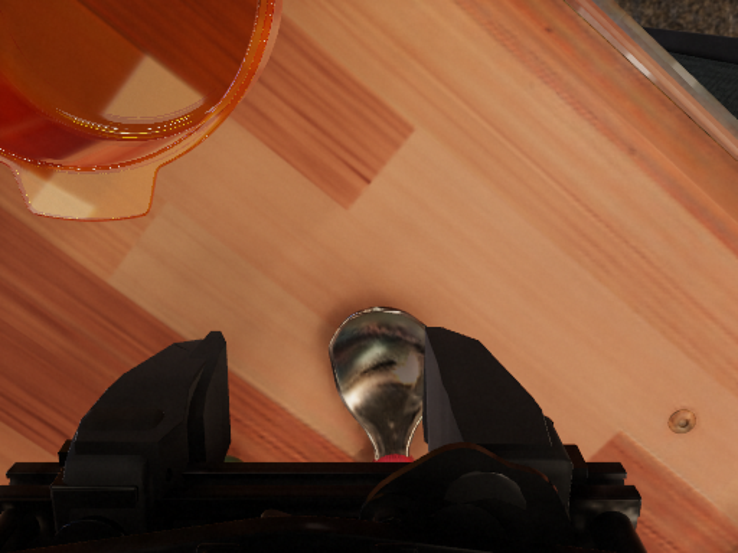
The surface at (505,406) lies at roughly 4.6 inches from the camera.
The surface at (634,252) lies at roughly 8.0 inches from the camera.
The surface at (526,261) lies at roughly 8.1 inches from the camera.
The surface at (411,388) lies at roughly 8.5 inches from the camera.
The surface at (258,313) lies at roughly 8.3 inches from the camera.
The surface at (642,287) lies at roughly 8.2 inches from the camera.
